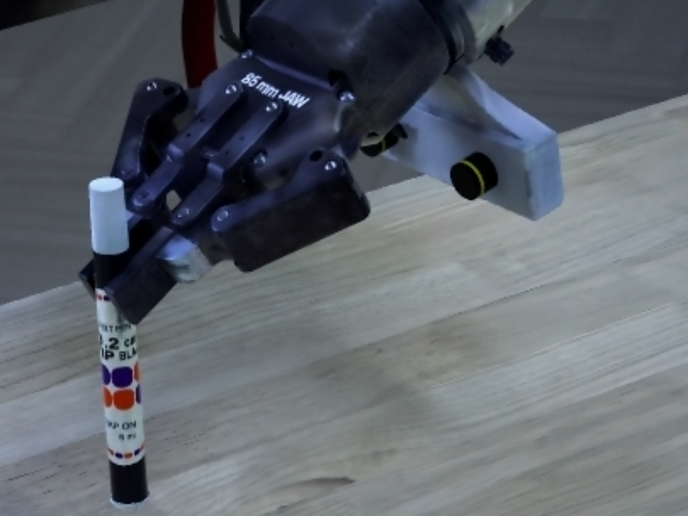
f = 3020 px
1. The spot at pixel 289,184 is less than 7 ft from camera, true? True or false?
true
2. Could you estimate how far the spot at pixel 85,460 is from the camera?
about 4 ft
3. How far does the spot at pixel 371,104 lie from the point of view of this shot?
about 4 ft
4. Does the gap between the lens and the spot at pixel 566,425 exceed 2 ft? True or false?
true
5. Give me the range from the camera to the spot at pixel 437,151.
about 4 ft
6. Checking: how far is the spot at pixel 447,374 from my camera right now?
about 5 ft
